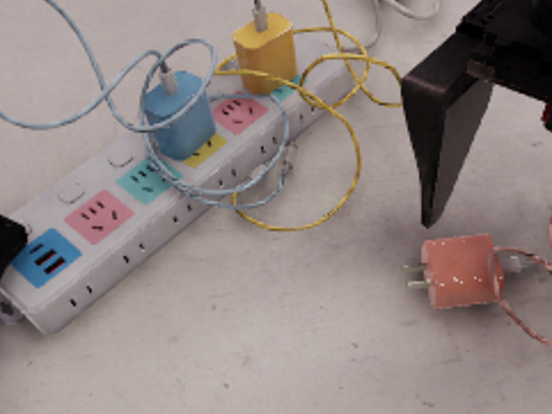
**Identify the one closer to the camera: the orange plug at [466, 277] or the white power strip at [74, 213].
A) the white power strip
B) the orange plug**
B

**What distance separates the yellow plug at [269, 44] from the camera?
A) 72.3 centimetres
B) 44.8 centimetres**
B

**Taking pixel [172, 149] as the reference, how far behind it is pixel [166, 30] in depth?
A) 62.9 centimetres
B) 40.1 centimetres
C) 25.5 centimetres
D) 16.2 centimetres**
D

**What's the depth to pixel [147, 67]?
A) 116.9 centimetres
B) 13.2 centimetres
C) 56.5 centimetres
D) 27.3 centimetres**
C

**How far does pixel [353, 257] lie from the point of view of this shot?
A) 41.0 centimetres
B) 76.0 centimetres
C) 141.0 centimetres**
A

